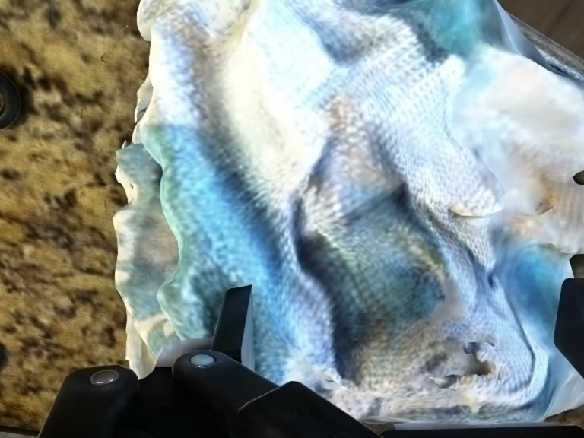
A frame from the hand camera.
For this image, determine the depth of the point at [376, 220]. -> 164 mm.
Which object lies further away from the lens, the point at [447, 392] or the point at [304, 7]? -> The point at [447, 392].
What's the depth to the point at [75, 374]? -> 108 mm.
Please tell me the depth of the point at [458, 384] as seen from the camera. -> 172 mm.
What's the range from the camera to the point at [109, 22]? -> 193 mm.
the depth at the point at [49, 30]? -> 194 mm.
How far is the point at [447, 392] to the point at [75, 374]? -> 124 mm.
